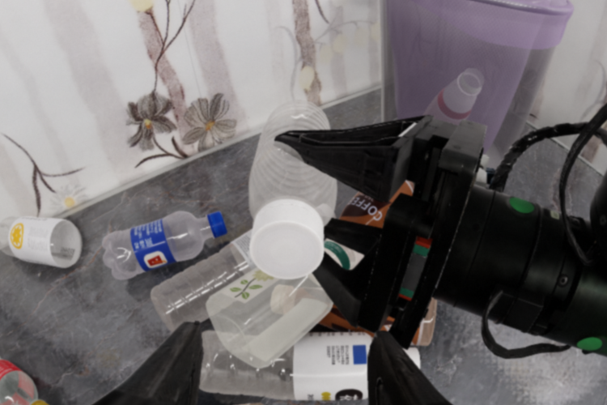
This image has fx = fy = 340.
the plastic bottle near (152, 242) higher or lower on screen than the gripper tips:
higher
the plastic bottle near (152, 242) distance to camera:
0.36 m
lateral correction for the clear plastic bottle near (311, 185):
right
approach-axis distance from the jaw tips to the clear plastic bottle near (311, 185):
0.08 m
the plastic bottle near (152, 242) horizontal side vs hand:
left
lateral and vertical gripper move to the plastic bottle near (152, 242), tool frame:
left 0.16 m; down 0.14 m
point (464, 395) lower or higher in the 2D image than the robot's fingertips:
lower
